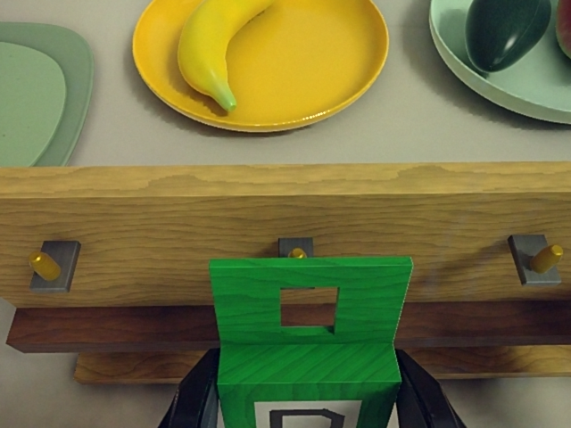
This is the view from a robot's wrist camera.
How much extra depth does the yellow banana @ <213, 17> have over the surface at <206, 235>? Tell me briefly. Around 20.6 cm, I think.
camera-to-surface at <87, 380> minus camera-to-surface at <181, 335>? Tell me briefly. Looks like 5.3 cm.
Range to the surface at <326, 239>? Tell me briefly. Approximately 13.1 cm.
what depth is the surface at <87, 46> at
Tell me briefly. The surface at <87, 46> sits about 36.6 cm away.
